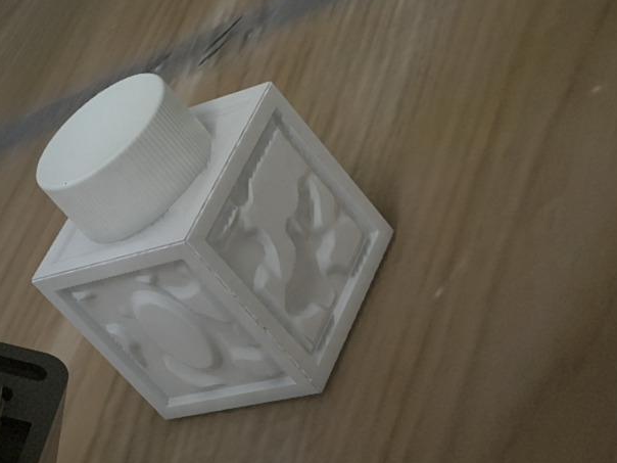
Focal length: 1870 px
**is the camera less than 20cm away from the white cube at pixel (310, 249)
A: Yes B: No**
B

**Looking at this photo, what's the depth of the spot at (296, 93)?
A: 104.5cm B: 54.7cm**
B

**What distance is the white bottle cap at pixel (148, 138) from the camera at?
A: 41.1cm B: 66.6cm**
A

